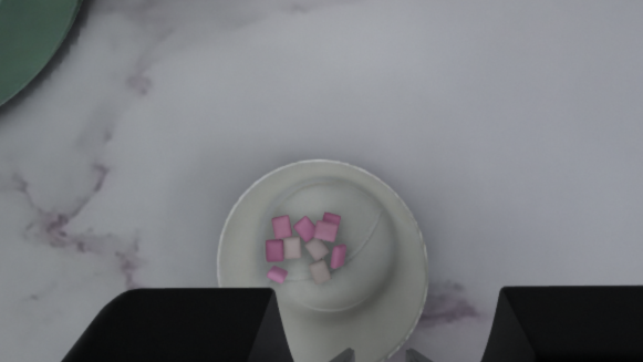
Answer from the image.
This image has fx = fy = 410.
measured fingertip distance to the point at (456, 196)	15 centimeters.
measured fingertip distance to the point at (416, 257)	10 centimeters.
